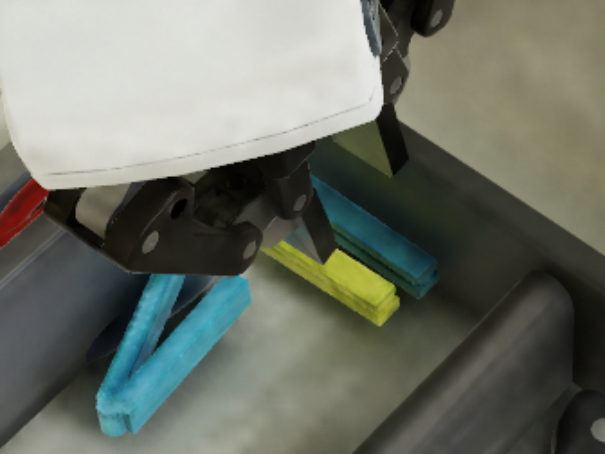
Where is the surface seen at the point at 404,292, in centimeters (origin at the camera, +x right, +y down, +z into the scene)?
(3.0, 2.0, 62.1)

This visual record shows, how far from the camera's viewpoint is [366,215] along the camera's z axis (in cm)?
61.7

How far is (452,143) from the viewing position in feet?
2.075

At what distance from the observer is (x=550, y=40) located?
557 mm

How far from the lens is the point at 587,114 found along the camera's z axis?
567mm

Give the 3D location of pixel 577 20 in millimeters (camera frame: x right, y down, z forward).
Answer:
(71, -54, 542)

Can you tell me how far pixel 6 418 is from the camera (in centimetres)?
59.2

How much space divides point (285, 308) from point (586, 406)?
0.317 ft

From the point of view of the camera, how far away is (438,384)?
1.839 ft

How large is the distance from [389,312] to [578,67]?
9.6cm

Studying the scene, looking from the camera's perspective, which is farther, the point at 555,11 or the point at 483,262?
the point at 483,262

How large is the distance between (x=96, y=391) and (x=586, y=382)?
0.141m

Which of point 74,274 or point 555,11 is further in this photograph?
point 74,274

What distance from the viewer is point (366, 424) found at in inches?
23.48

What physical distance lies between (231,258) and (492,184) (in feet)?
0.365

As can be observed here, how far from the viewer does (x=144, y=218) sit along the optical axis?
18.23 inches

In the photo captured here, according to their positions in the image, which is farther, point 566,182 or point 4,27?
point 566,182
